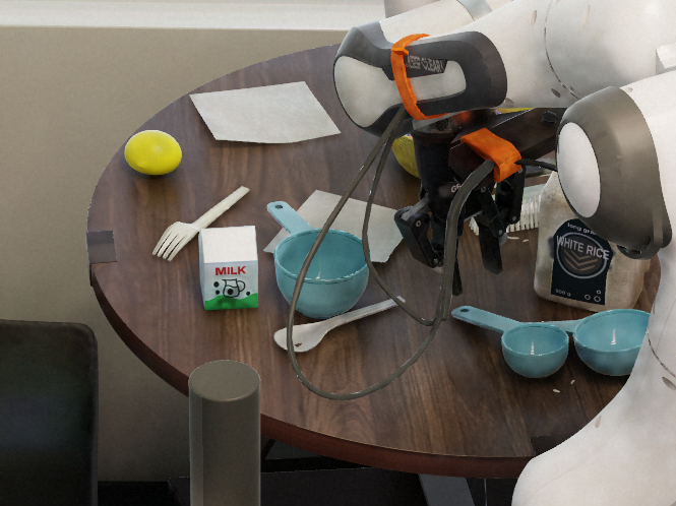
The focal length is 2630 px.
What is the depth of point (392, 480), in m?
2.96
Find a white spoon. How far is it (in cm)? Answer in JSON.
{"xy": [319, 328], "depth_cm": 245.9}
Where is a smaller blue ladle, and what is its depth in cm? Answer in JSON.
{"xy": [527, 351], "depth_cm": 243.5}
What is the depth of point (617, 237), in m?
1.84
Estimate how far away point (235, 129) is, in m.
2.75
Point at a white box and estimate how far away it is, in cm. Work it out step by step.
Location: (238, 264)
Opposite edges: (226, 227), (230, 308)
Span in pixels = √((230 − 226)² + (308 − 227)²) = 81 px
Real span ≈ 7.9 cm
Depth = focal length × real span ÷ span in pixels = 2630 × 7.9 ÷ 81 = 256.5 cm
